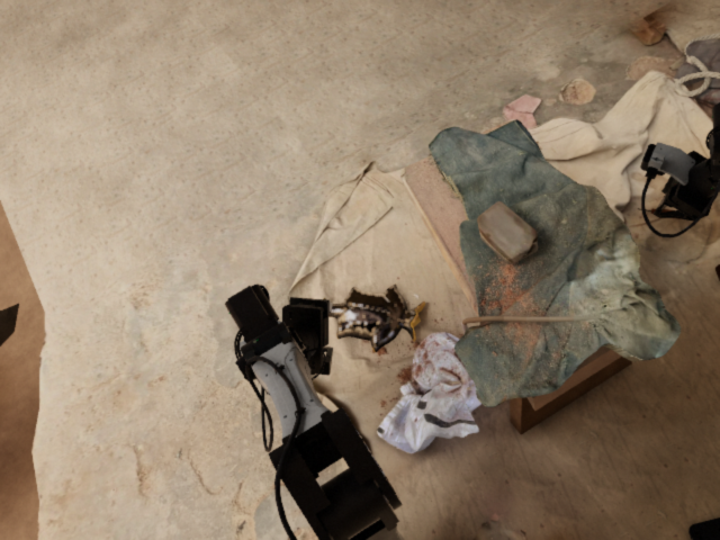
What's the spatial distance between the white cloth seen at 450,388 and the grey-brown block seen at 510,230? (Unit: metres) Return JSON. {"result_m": 0.270}
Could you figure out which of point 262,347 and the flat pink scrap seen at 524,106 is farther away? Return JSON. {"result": "flat pink scrap seen at 524,106"}
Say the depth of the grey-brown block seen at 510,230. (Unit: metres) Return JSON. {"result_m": 0.994}
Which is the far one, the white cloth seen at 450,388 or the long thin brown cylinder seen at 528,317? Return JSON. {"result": "white cloth"}
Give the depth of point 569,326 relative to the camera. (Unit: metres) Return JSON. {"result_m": 0.928}
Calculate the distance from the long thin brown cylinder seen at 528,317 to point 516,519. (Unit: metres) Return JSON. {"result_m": 0.330}
